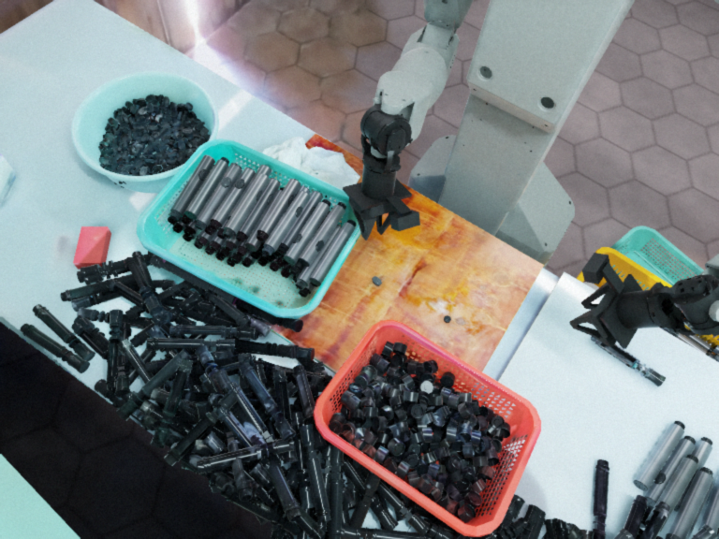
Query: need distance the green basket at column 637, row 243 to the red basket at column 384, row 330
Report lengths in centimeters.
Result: 140 centimetres
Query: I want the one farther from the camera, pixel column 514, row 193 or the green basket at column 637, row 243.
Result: The green basket at column 637, row 243
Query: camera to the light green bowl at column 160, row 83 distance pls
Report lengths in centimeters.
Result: 132 centimetres
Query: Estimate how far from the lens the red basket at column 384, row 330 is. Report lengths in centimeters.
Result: 105 centimetres
